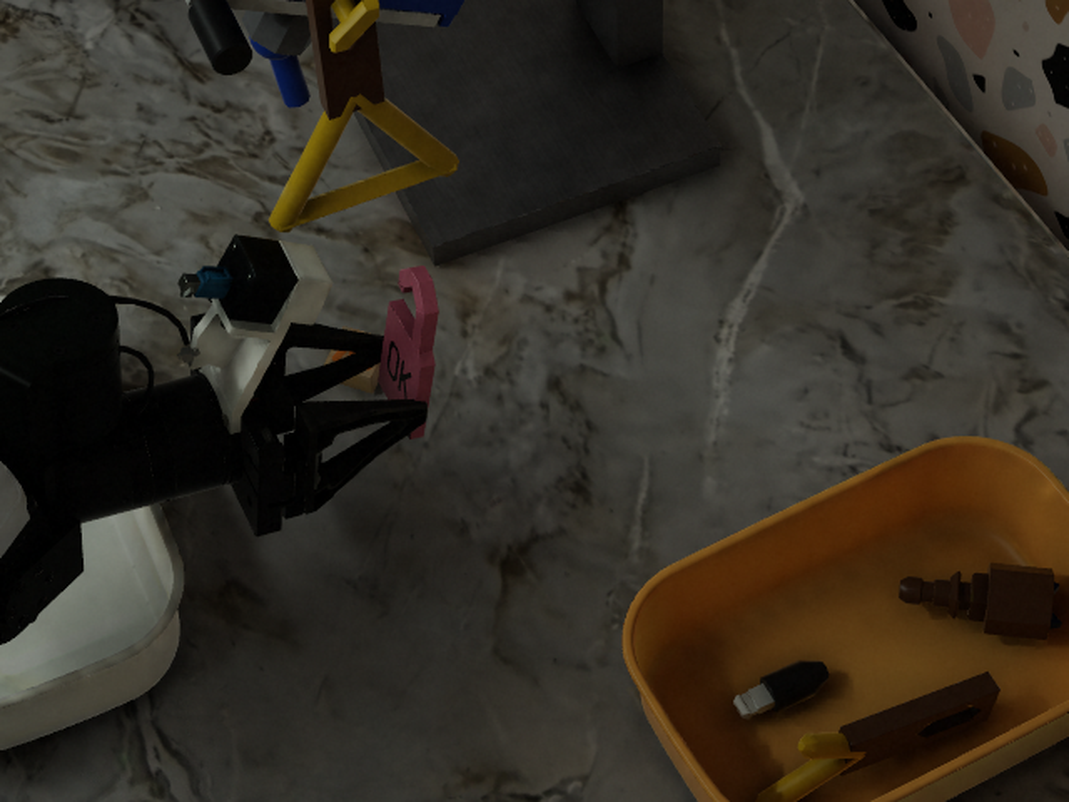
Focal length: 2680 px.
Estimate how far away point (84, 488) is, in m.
1.28
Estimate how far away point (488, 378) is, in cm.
147.9
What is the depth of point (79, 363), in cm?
122.0
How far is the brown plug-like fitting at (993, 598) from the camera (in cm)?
134.0
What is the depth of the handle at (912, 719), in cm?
133.4
